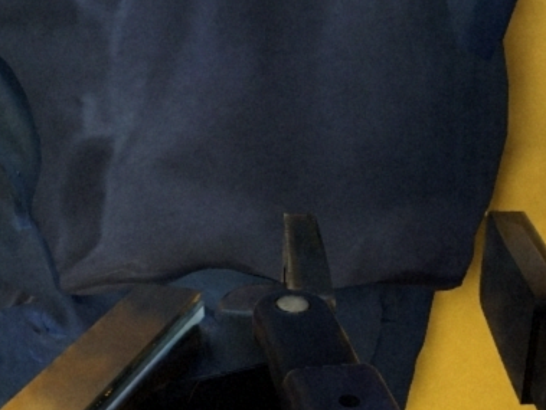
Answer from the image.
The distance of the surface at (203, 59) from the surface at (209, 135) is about two centimetres.
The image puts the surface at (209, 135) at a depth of twenty centimetres.
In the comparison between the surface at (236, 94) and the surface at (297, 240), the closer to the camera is the surface at (297, 240).
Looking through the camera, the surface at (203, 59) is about nineteen centimetres away.
